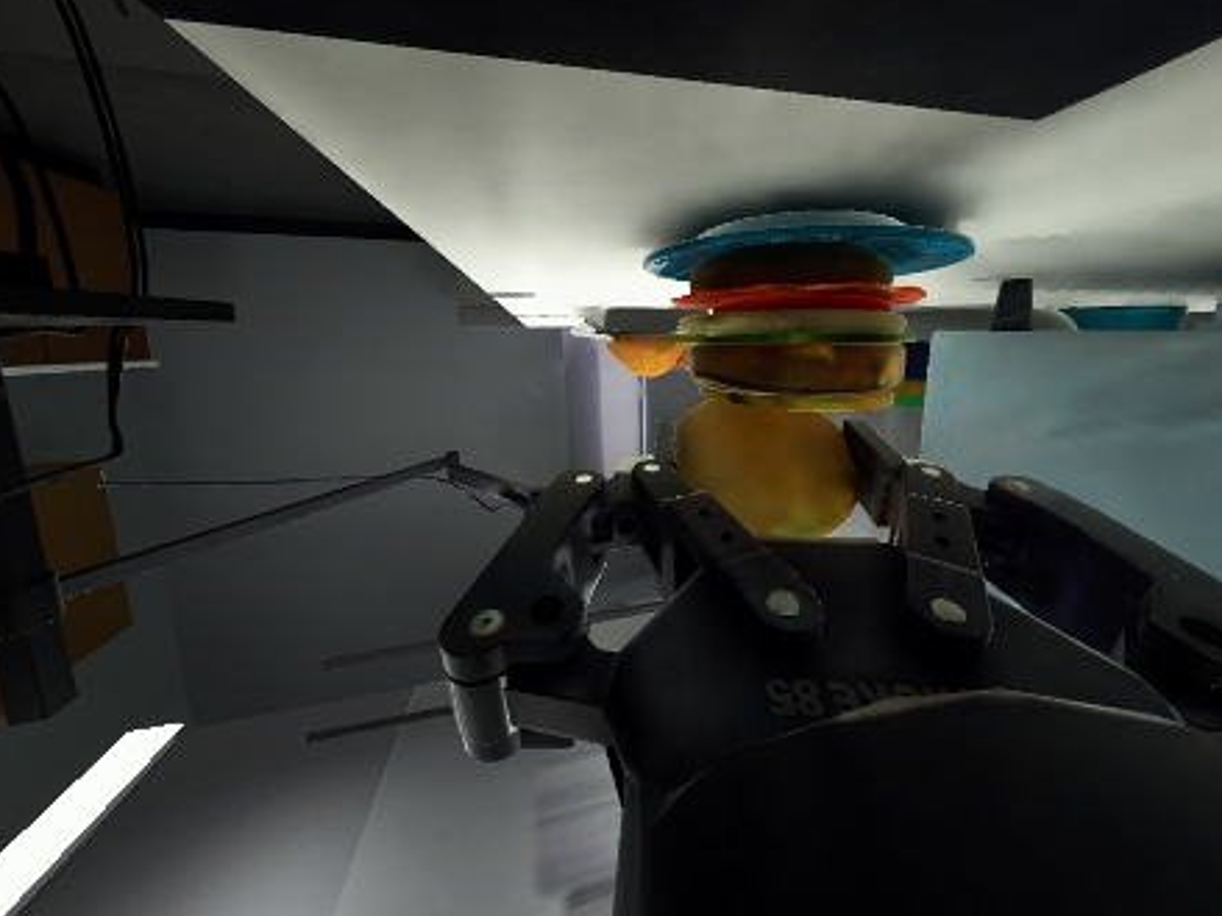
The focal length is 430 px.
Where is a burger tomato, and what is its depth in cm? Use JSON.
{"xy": [780, 299], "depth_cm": 11.8}
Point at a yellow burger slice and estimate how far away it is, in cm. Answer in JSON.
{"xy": [855, 399], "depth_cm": 11.4}
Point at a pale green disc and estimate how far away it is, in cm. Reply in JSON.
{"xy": [769, 324], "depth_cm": 11.3}
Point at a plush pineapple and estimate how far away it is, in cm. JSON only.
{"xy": [638, 346], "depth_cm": 45.1}
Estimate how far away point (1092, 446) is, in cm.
20.1
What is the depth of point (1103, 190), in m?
0.098
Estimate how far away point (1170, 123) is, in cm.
6.7
